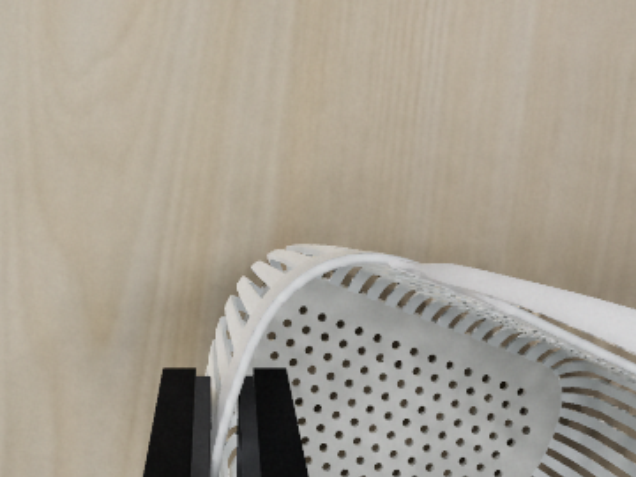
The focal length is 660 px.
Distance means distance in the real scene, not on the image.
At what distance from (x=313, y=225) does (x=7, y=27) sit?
0.118 metres

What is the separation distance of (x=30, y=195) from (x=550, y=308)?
16.8cm

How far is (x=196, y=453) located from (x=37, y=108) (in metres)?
0.139

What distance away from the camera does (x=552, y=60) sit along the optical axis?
0.236 meters

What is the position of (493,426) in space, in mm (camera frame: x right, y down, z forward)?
(55, 61, 226)

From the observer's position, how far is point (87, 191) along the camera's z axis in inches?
8.15

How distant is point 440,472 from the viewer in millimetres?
224

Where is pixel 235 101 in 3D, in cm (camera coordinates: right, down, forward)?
(-2.8, -4.5, 21.5)

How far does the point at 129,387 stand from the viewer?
0.213m

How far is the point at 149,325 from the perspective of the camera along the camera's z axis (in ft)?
0.700

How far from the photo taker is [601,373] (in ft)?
0.710

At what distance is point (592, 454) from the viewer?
0.810ft

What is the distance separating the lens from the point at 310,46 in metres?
0.220

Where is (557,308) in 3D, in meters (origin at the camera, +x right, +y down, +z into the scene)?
(0.029, 0.009, 0.089)

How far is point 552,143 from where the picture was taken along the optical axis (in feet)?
0.781
